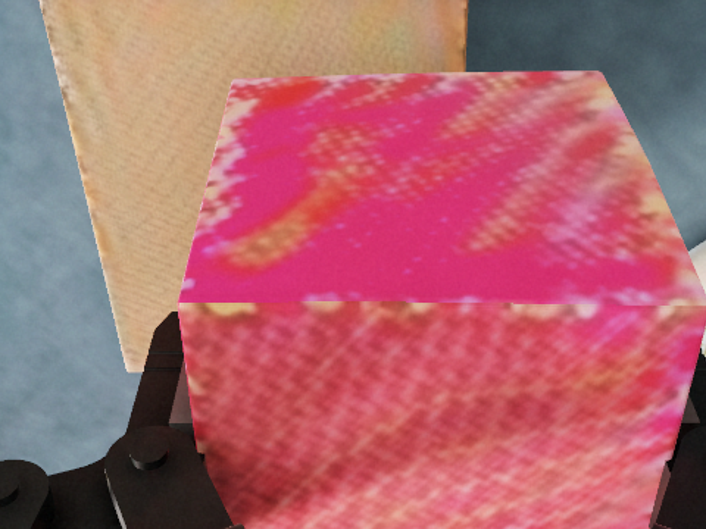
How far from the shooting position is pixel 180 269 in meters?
0.241

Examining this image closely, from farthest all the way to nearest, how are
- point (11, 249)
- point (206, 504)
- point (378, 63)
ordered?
1. point (11, 249)
2. point (378, 63)
3. point (206, 504)

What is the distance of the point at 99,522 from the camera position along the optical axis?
0.129 meters

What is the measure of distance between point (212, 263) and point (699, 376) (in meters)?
0.077

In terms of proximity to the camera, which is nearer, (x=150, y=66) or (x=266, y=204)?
(x=266, y=204)

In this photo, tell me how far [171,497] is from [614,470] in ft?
0.201

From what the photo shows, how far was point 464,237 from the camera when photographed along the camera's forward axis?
134 millimetres

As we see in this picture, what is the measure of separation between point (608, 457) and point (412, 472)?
2.7 cm

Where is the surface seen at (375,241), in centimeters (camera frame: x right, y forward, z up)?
(0.3, 13.4, 0.3)

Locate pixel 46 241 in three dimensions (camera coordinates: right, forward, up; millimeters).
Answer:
(-96, 309, 7)

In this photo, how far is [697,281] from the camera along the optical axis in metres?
0.125

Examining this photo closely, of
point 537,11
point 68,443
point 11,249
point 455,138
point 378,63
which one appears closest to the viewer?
point 455,138

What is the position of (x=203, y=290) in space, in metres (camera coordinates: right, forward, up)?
(-0.019, 0.126, -0.003)

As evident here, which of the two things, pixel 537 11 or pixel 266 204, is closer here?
pixel 266 204

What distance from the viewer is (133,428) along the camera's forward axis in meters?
0.143

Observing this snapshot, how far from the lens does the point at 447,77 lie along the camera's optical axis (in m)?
0.177

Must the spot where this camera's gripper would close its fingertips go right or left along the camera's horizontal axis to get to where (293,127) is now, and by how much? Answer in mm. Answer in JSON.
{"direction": "left", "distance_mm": 22}

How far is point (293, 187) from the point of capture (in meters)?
0.146

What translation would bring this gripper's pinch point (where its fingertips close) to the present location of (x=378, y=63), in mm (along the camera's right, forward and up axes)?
(-6, 37, 54)

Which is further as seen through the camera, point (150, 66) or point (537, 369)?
point (150, 66)

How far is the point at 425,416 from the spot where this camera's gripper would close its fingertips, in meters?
0.041

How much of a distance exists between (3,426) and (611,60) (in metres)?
0.243

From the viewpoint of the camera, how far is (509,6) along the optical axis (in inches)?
10.40

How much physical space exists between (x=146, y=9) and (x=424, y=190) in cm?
9.0

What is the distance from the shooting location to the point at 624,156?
0.151m

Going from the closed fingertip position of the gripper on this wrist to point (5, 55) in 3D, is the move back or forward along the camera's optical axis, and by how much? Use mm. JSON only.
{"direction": "forward", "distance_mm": 101}

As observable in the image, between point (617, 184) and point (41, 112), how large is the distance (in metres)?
0.192
